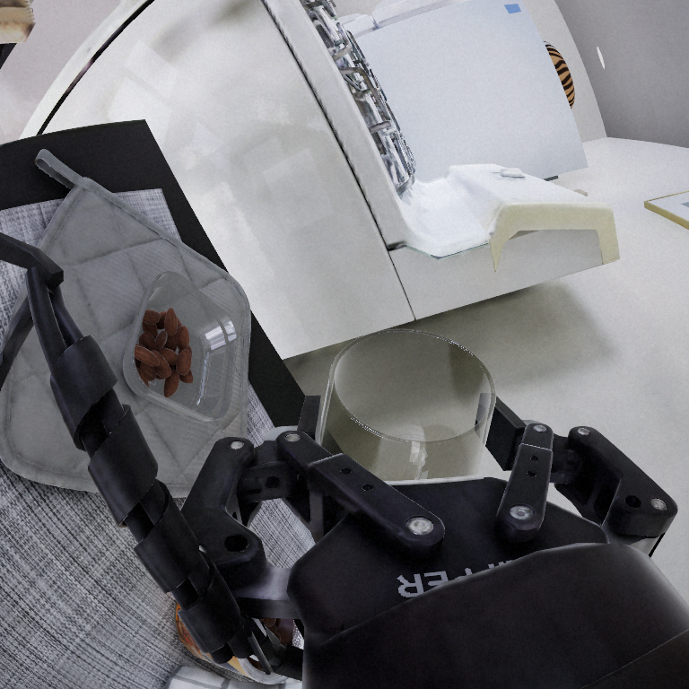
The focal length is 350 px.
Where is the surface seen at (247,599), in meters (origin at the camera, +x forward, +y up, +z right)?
(0.060, -0.056, -0.021)

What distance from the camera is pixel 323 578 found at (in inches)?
2.41

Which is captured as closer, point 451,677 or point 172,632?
point 451,677

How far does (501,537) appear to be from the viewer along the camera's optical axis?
6.9 cm

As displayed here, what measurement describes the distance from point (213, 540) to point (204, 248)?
0.31 m

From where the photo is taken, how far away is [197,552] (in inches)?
1.95

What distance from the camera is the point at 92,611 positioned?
0.404 ft

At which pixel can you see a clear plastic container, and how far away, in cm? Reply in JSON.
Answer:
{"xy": [212, 357], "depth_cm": 26.5}

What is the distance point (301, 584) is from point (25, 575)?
0.586ft

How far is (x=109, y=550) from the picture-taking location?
6.02 inches

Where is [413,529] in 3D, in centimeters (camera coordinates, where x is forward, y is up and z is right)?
(6.7, -4.0, 1.5)

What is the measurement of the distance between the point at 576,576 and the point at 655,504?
0.233 ft

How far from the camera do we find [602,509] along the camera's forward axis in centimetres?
9.2

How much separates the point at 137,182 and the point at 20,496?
0.855ft

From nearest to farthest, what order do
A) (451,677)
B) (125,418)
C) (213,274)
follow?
1. (451,677)
2. (125,418)
3. (213,274)

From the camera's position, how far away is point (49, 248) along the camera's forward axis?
0.16 meters

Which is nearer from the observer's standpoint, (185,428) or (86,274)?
(86,274)

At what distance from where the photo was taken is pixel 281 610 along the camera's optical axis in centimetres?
6.2
